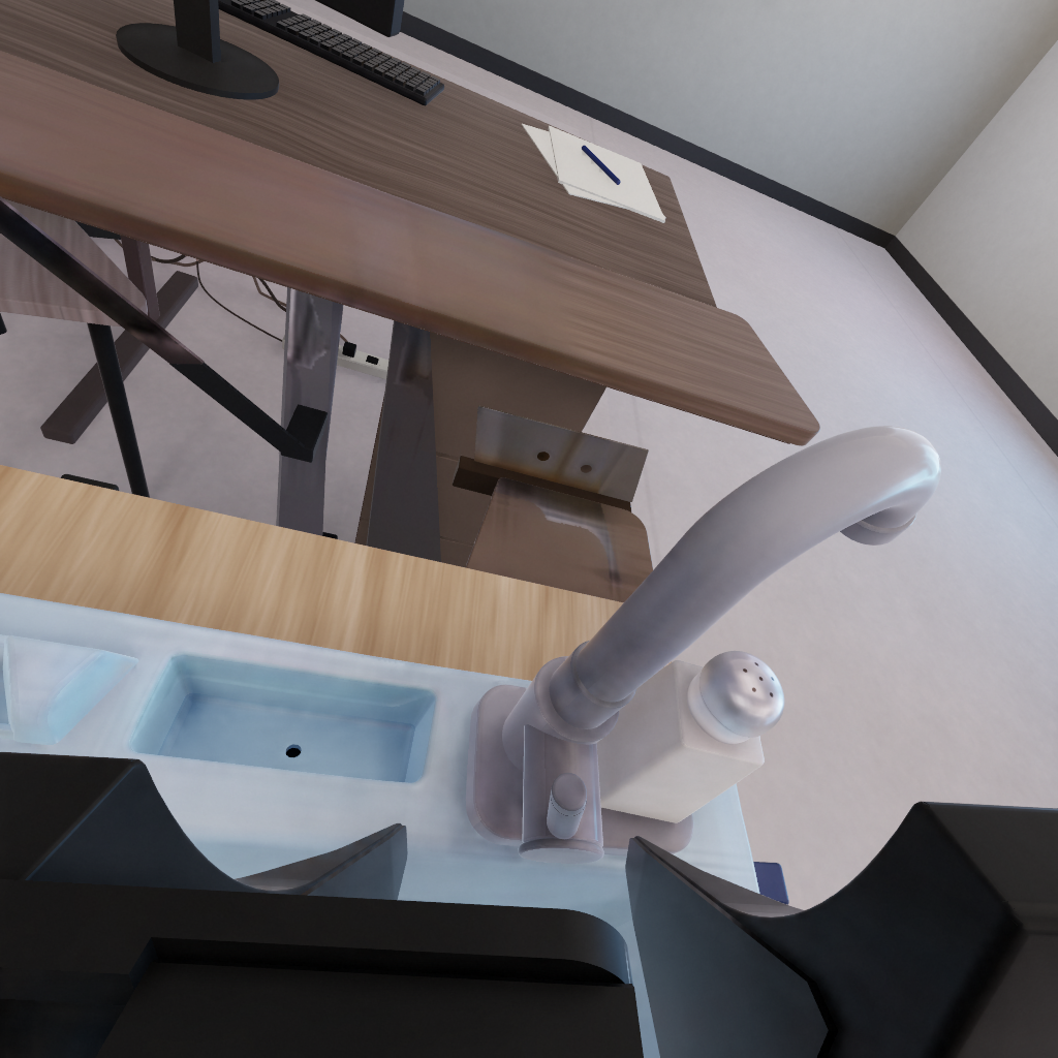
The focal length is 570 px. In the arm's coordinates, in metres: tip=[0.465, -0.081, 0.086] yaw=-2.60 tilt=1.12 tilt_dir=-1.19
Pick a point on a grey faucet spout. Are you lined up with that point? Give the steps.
Grey faucet spout: at (835, 487)
Spot straight below the gripper: (442, 889)
Offset right in the image ≈ 0.031 m
Offset up in the image ≈ 0.050 m
Image right, in the arm's axes = (cos(yaw), sin(yaw)) = (cos(-2.60), sin(-2.60)) = (-0.857, -0.516)
Image up, in the arm's axes = (-sin(yaw), cos(yaw)) = (0.516, -0.857)
Move = offset right × image right + offset up × image up = 0.031 × (-0.857, -0.516) + 0.050 × (0.516, -0.857) = (-0.001, -0.059) m
Goal = tip + move = (0.465, -0.081) + (-0.001, -0.059) = (0.464, -0.140) m
Length of the move = √((-0.001)² + (-0.059)²) = 0.059 m
Lined up (within 0.02 m)? 0.059 ≥ 0.02, so no
